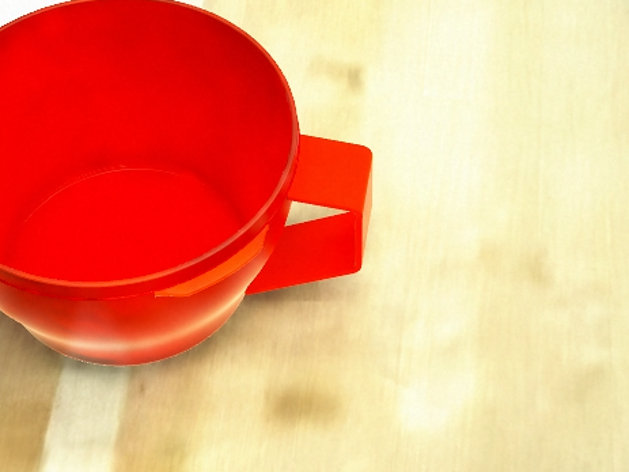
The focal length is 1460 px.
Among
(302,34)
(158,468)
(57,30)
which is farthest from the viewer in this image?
(302,34)

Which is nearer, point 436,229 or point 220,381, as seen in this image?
point 220,381

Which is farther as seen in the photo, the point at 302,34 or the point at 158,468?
the point at 302,34

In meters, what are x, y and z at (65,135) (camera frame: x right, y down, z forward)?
(-0.102, -0.041, 0.595)

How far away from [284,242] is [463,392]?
0.090 m

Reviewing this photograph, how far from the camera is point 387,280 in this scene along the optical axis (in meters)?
0.582

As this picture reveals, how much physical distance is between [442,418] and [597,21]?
22.2cm

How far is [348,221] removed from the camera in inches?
22.10

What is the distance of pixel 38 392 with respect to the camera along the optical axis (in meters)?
0.551

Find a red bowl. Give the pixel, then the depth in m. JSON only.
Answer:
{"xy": [118, 192], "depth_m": 0.604}

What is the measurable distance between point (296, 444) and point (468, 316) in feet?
0.286

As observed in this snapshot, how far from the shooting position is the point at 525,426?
0.543 meters

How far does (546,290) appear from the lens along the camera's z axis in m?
0.580

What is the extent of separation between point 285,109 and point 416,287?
0.093m

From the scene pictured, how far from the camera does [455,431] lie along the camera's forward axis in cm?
54.2

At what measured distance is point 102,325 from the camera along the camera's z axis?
50.1cm

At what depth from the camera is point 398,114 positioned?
635mm

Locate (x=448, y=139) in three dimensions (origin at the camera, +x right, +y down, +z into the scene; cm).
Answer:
(5.7, -4.1, 62.7)
